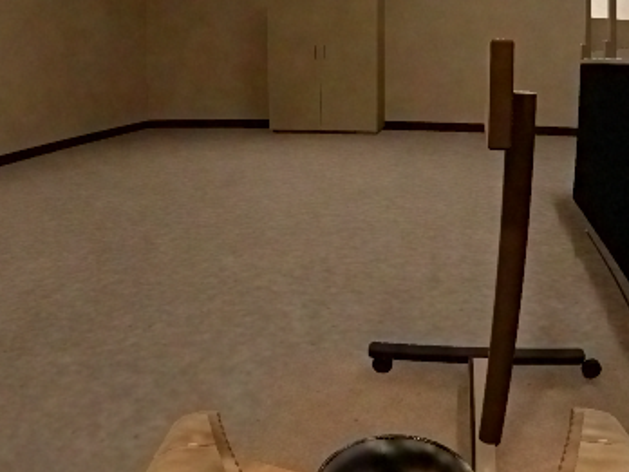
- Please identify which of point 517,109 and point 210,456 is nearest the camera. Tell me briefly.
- The nearer one is point 210,456.
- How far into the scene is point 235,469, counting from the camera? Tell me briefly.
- About 4.2 inches from the camera.
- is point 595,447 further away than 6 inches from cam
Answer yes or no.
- No.
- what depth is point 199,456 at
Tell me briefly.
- I'd estimate 4.5 inches.
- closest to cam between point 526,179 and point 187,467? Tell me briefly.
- It's point 187,467.
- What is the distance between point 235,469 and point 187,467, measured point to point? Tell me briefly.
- Approximately 0.4 inches.
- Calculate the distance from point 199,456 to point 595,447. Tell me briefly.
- It's about 3.8 inches.
